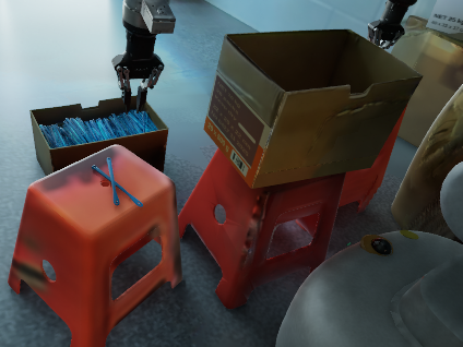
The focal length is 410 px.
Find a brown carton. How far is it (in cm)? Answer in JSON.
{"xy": [322, 104], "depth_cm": 72.3}
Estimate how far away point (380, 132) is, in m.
0.852
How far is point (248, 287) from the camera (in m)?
0.974
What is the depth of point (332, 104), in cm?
73.4
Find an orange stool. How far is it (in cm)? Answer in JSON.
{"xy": [88, 241], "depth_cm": 69.4}
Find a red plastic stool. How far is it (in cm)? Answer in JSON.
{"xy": [250, 261], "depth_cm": 92.5}
